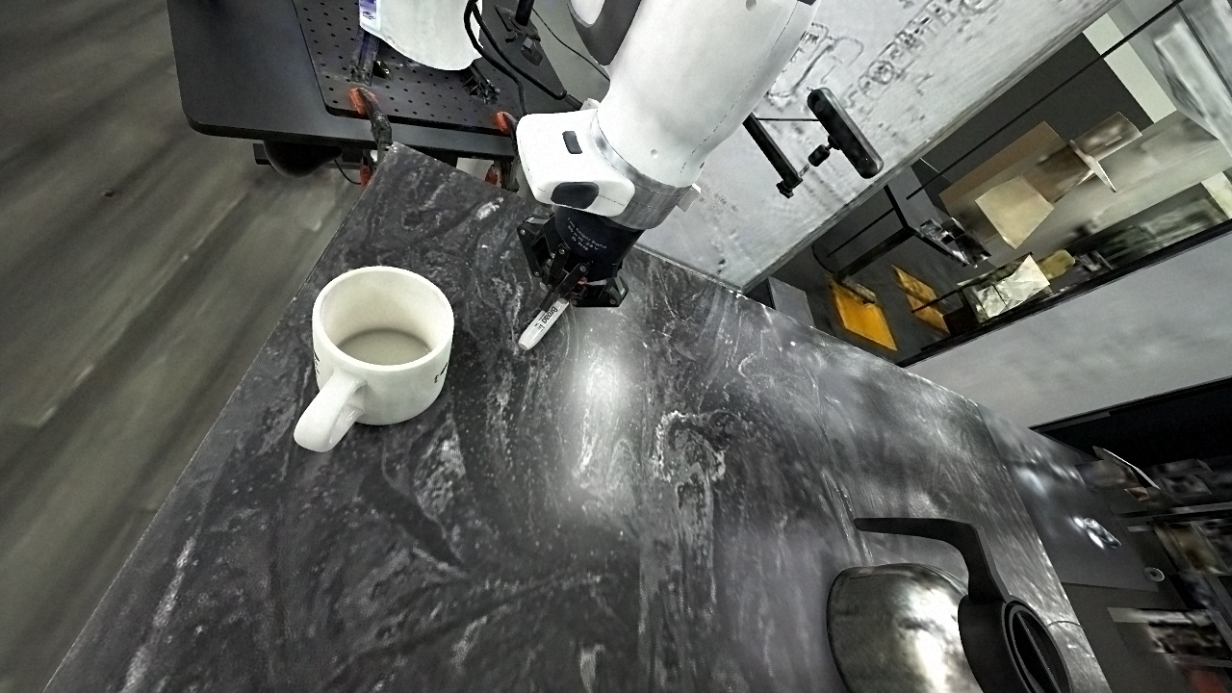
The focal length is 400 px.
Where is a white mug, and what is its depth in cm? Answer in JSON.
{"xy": [369, 360], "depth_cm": 36.5}
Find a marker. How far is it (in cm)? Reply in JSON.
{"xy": [531, 338], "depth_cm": 44.6}
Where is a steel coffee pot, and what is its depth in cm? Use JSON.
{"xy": [887, 625], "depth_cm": 40.7}
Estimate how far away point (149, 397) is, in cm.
100.9
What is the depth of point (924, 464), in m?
0.73
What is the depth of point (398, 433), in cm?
35.3
